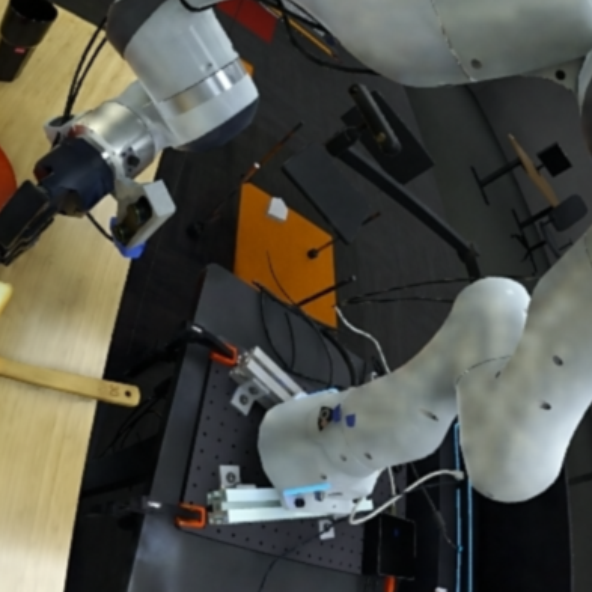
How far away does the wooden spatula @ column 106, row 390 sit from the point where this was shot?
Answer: 51.1 cm.
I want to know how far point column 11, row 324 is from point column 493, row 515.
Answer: 89.1 cm.
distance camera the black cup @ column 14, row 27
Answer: 51.9 cm.
